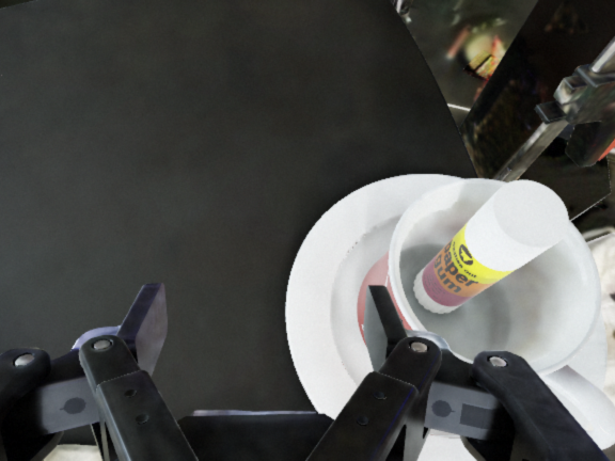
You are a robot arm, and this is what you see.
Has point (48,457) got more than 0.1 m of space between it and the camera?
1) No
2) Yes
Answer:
2
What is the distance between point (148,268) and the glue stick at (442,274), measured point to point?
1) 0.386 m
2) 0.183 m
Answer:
2
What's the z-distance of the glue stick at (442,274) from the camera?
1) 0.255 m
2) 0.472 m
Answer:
1
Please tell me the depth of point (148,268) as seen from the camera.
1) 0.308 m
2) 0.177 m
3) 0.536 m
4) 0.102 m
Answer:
1
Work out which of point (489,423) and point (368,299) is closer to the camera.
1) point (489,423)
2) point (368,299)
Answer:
1
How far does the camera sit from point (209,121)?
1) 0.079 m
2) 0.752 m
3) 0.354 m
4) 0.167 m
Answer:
3
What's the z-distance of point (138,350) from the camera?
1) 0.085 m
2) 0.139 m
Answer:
2
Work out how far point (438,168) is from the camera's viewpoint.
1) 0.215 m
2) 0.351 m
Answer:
2
